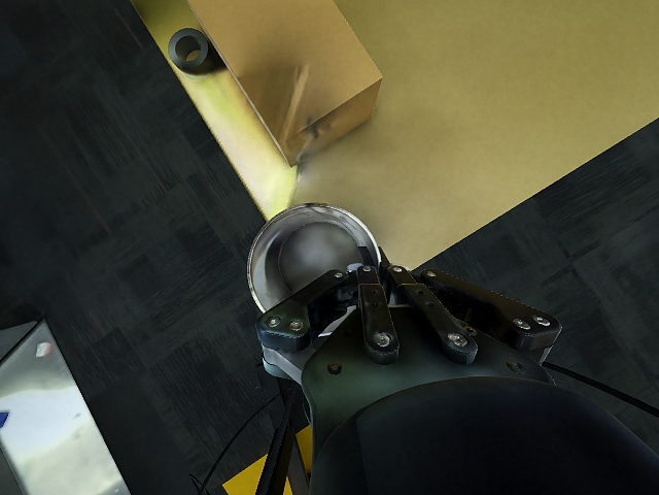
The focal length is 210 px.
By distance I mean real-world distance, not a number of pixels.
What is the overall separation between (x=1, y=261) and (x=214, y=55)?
1580 millimetres

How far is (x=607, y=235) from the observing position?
0.90 meters

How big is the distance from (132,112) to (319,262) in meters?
1.34

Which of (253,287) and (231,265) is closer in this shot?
(253,287)

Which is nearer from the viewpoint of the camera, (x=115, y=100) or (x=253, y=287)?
(x=253, y=287)

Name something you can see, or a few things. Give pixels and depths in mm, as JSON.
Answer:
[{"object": "brown box", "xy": [307, 104], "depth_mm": 209}]

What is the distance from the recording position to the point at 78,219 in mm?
958

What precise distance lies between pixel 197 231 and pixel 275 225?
0.97 m

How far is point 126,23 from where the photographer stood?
96.6cm

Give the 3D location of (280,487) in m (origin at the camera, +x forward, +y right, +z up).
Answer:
(0.658, -0.156, -0.764)

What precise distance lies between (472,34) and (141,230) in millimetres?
1269

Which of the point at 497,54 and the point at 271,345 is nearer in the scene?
the point at 271,345

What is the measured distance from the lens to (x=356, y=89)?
8.18 inches

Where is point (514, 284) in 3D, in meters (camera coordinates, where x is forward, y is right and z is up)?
(0.904, 0.811, -0.160)

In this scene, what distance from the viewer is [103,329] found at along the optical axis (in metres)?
0.95

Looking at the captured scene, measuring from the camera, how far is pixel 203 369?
93.4 cm

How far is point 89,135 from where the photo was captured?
0.96 metres

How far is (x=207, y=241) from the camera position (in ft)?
3.09
